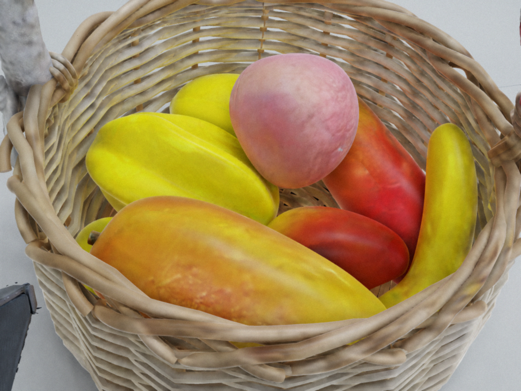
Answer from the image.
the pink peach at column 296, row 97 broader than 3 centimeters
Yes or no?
Yes

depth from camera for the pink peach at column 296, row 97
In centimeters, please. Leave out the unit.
24.6

